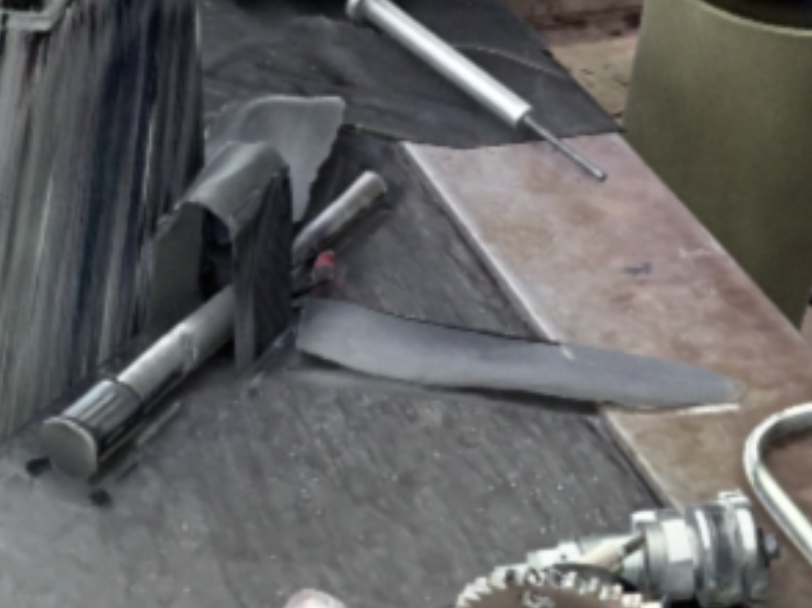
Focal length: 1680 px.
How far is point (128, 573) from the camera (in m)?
0.539
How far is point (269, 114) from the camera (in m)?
0.707
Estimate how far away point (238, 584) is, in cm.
54.1
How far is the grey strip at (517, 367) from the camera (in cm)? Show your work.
Actual span ≈ 16.0 cm
Endpoints: (298, 328), (718, 403)
Span in pixels = √((718 - 298)² + (403 - 328)²) = 427 px
Depth = focal length × actual span / span in pixels = 1680 × 16.0 / 427 = 63.0 cm
